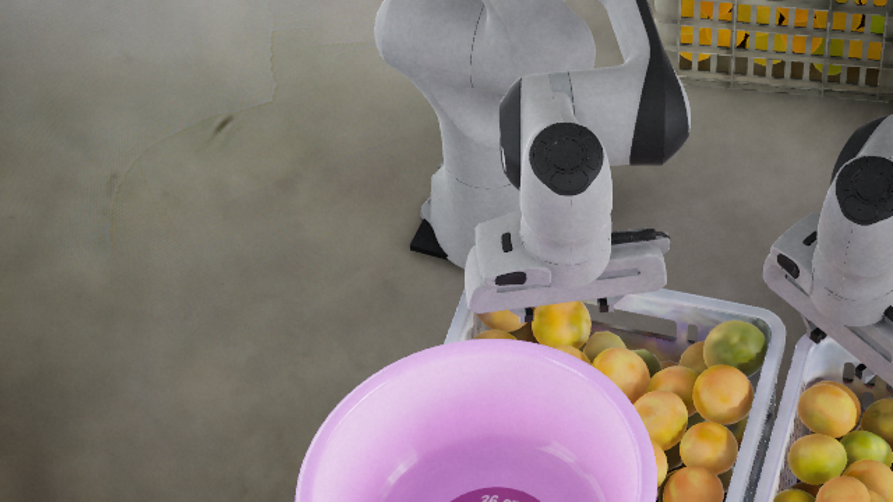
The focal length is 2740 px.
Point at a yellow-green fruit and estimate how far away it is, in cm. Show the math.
Location: (828, 456)
Opposite edges: (788, 459), (846, 459)
Size in the image = 846 − 788 = 58 px
Physical size ≈ 6.1 cm
Distance = focal length × physical size / size in the image = 2740 × 6.1 / 58 = 288.2 cm
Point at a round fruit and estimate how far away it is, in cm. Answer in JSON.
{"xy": [708, 448], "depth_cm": 283.6}
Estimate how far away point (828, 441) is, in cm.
285.9
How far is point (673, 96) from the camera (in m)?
2.61
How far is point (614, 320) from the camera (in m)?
3.30
